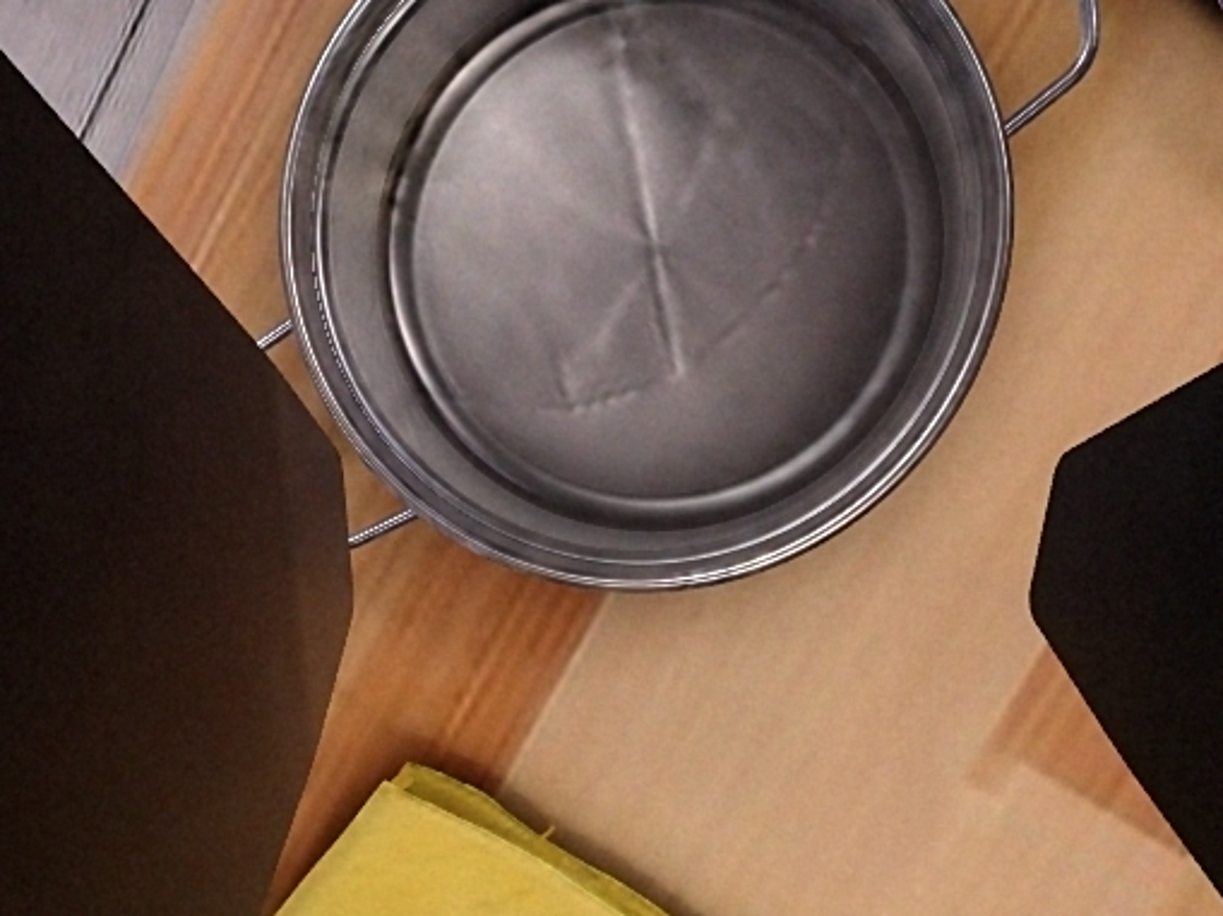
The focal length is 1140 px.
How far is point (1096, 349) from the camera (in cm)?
16.7
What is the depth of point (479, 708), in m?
0.187
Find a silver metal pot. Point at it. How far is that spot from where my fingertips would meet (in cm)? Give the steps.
Where the fingertips would meet: at (694, 525), depth ≈ 7.2 cm
Silver metal pot: at (573, 195), depth ≈ 18.3 cm
Forward = object depth − fingertip depth = 18.3 − 7.2 = 11.1 cm
Right of the fingertips ≈ -0.6 cm
Down from the fingertips ≈ -3.9 cm
Straight-line distance = √(forward² + right² + down²) = √(11.1² + (-0.6)² + (-3.9)²) = 11.8 cm
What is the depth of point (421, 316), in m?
0.188
